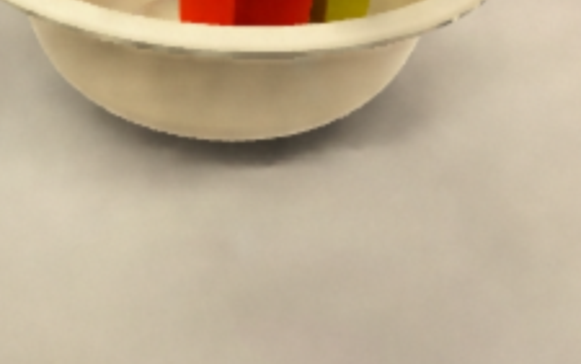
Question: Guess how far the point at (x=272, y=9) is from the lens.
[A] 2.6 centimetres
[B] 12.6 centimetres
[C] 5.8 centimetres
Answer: B

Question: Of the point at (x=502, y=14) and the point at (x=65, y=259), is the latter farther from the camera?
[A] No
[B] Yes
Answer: A

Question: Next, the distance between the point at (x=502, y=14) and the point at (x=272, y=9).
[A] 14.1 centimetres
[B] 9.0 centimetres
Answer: A

